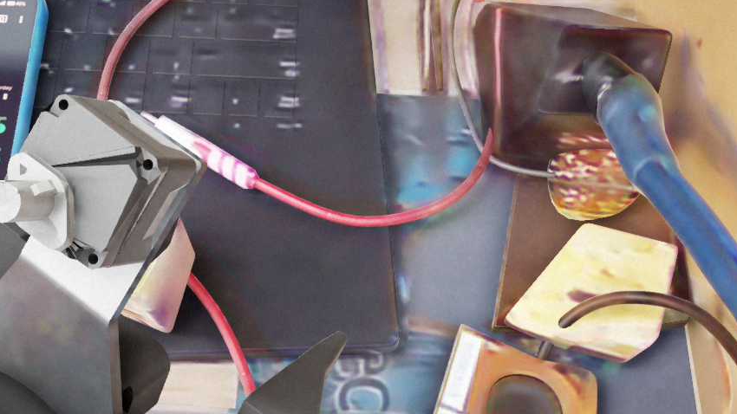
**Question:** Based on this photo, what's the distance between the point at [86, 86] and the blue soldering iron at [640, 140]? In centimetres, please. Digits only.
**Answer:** 23.4

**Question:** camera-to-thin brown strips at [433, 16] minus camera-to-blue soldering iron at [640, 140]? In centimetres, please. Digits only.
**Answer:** 14.2

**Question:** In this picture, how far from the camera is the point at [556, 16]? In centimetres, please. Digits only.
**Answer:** 44.7

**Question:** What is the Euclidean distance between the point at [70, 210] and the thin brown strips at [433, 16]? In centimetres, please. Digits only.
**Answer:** 31.7

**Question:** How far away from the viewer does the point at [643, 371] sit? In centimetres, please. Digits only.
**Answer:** 41.6

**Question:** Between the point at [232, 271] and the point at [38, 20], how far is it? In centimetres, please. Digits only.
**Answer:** 14.1

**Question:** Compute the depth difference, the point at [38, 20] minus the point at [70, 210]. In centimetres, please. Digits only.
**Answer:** 25.3

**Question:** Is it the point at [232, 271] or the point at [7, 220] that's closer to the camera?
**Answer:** point at [7, 220]

